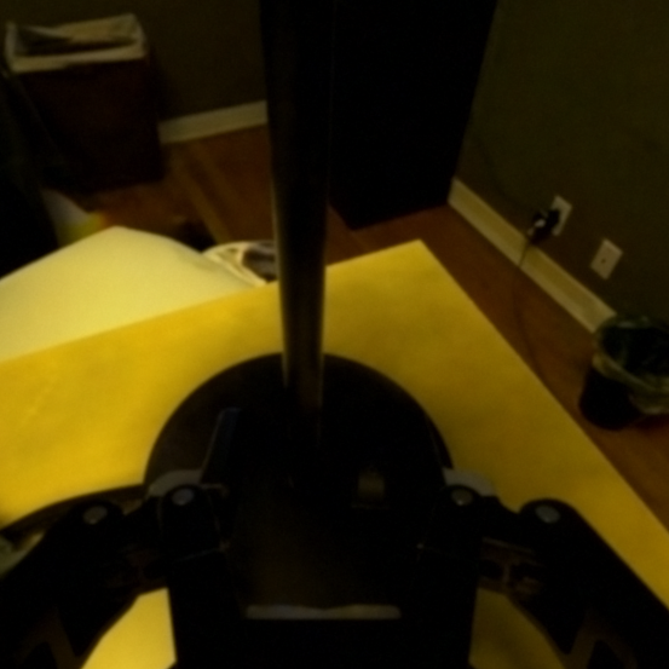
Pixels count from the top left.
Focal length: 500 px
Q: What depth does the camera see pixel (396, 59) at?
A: Approx. 1.57 m
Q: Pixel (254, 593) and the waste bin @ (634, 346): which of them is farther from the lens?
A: The waste bin @ (634, 346)
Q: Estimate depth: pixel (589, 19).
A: Approx. 1.45 m
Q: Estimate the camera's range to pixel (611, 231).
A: Approx. 1.60 m
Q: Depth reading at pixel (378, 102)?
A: Approx. 1.65 m
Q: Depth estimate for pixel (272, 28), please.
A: Approx. 0.07 m
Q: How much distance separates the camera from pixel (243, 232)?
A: Approx. 2.01 m
